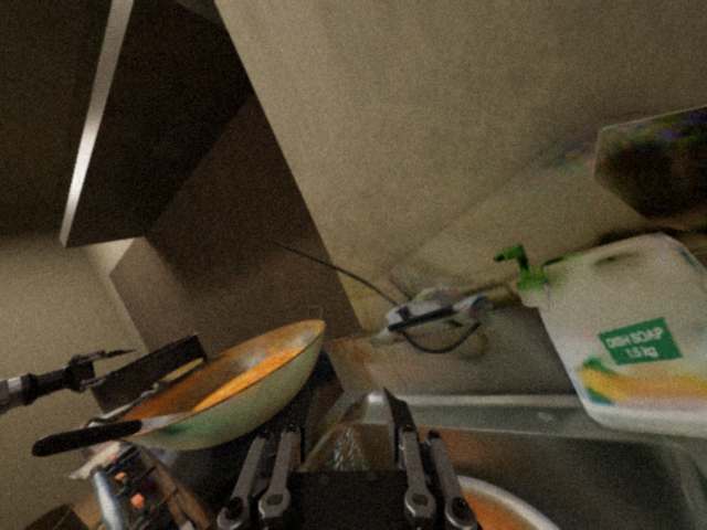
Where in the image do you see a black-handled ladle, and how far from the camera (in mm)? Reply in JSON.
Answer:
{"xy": [55, 444], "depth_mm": 298}

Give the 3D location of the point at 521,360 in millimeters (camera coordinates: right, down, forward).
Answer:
(288, 163, 418)

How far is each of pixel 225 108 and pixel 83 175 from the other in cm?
64.8

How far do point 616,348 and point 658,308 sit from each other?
2.38 inches

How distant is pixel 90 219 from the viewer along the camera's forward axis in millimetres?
1297

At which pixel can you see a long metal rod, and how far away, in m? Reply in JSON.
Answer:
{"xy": [103, 484], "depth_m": 0.803}

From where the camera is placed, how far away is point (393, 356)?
1.822 ft

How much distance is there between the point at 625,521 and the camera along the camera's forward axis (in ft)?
1.04

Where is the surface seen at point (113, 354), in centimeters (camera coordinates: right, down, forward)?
(-65.1, 24.4, 66.1)

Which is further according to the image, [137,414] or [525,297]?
[137,414]

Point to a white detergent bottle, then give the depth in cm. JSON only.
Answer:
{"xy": [656, 362], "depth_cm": 27.2}

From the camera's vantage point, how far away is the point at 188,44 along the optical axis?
0.68m

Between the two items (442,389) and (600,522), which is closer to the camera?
(600,522)

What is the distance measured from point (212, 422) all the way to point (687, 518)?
660 mm

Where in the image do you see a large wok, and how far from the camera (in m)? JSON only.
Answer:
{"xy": [224, 415], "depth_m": 0.442}

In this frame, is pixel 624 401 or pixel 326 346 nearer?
pixel 624 401

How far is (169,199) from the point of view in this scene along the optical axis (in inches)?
57.17

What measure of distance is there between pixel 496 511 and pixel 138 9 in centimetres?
121.9

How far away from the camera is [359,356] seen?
60.9cm

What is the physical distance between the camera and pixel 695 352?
25.3 centimetres

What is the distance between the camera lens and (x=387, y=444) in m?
0.51
